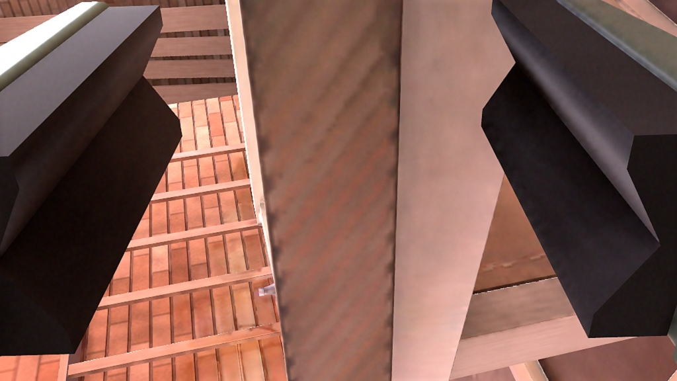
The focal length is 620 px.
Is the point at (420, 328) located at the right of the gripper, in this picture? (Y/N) Y.
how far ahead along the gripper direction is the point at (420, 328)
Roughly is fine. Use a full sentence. The fingertips would draw level with the point at (420, 328) after a forward move of 0.07 meters.
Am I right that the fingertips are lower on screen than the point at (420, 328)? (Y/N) N.
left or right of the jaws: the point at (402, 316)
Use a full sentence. For alignment with the point at (402, 316), the direction of travel is right.
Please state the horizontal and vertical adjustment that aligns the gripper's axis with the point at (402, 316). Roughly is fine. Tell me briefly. It's 0.02 meters to the right and 0.11 meters down.
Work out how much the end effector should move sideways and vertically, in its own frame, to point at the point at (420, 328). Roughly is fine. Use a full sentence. It's 0.03 meters to the right and 0.12 meters down in the gripper's frame.
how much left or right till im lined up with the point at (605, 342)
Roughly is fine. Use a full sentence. Measured sideways from the fingers, the position of the point at (605, 342) is 0.13 meters to the right.
